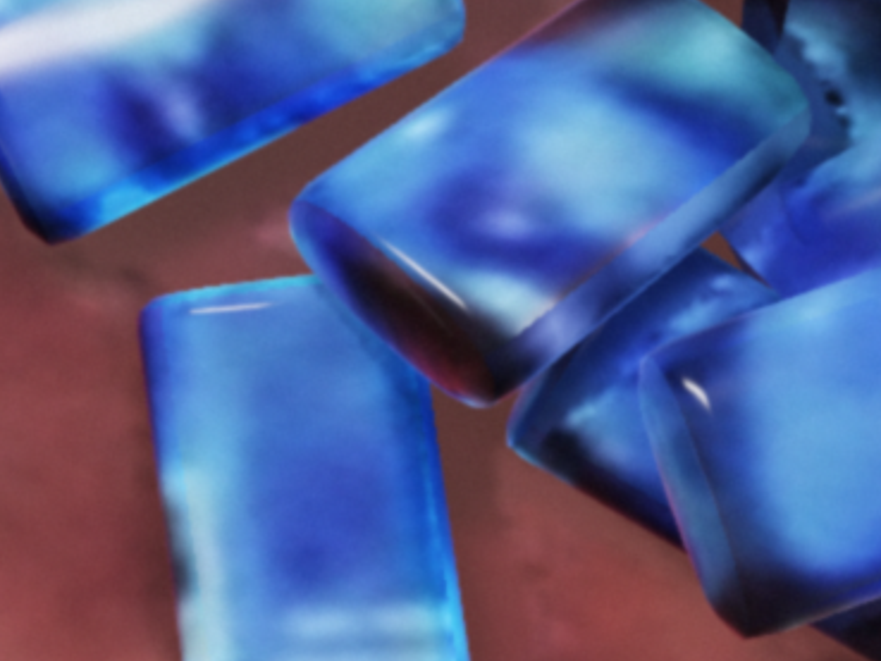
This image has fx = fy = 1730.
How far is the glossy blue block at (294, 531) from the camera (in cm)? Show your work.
Physical size: about 3.6 cm
Endpoints: (167, 550), (448, 509)
Size in the image = sqrt((448 - 167)^2 + (550 - 509)^2) = 284 px
Distance from the camera = focal length * physical size / size in the image = 1730 * 3.6 / 284 = 21.9 cm
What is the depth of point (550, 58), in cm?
21.6
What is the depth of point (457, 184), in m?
0.203
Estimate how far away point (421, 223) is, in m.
0.200
